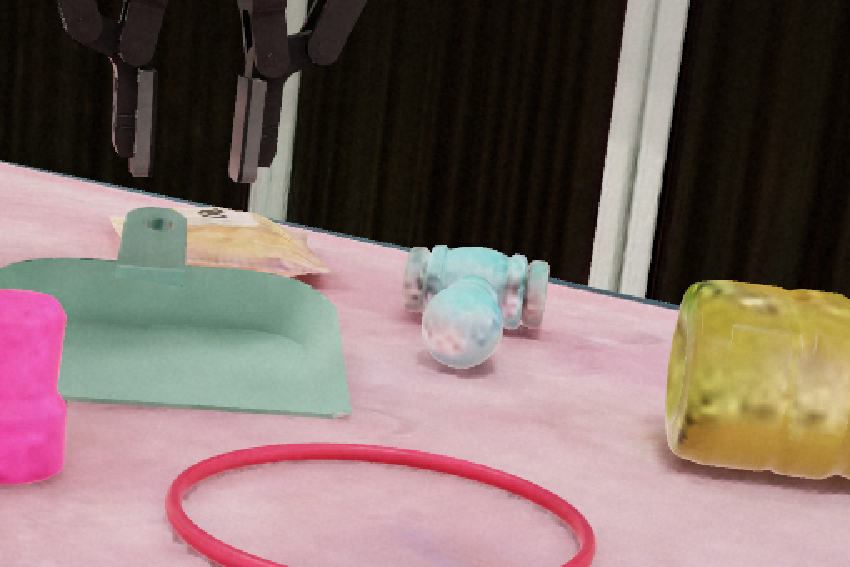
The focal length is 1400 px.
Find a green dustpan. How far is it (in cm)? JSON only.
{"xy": [209, 354], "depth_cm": 54.2}
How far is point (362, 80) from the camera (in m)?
1.598
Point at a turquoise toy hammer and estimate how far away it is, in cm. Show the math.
Pixel: (484, 277)
Edge pixels: (401, 299), (543, 316)
Span in pixels = sqrt((543 - 401)**2 + (316 - 299)**2) = 143 px
Actual span ~ 6.6 cm
Depth = focal length * actual span / span in pixels = 1400 * 6.6 / 143 = 64.6 cm
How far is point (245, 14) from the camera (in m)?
0.510
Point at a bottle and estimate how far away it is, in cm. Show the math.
Pixel: (782, 352)
Edge pixels: (784, 474), (805, 288)
Span in pixels = sqrt((805 - 784)**2 + (474 - 288)**2) = 187 px
Actual span ~ 6.1 cm
Depth = focal length * actual span / span in pixels = 1400 * 6.1 / 187 = 45.7 cm
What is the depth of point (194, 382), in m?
0.498
